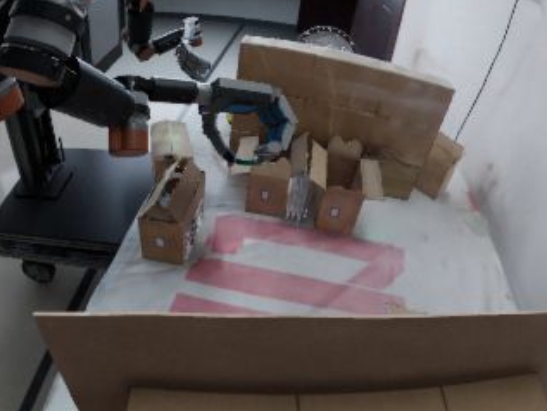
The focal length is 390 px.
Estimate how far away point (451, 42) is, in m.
1.543
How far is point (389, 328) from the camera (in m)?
0.386
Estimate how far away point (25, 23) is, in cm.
34.0
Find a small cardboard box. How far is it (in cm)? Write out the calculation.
Position in the image: (173, 249)
Edges: (154, 260), (184, 167)
Size in the image = sqrt((184 - 154)**2 + (260 - 167)**2) = 98 px
True size ~ 24.2 cm
Depth = focal length * true size / size in the image = 390 * 24.2 / 98 = 96.3 cm
